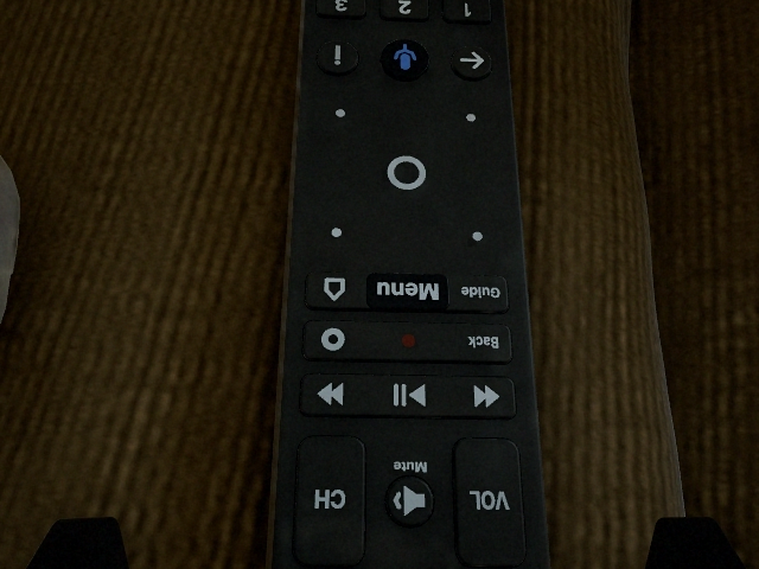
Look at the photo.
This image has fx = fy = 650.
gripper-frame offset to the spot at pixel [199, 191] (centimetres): left: 4.0 / up: 2.8 / forward: 7.0
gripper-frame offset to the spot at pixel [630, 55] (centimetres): right: 7.6 / up: 4.9 / forward: 14.2
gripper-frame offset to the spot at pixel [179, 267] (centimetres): left: 4.3 / up: 1.5 / forward: 5.6
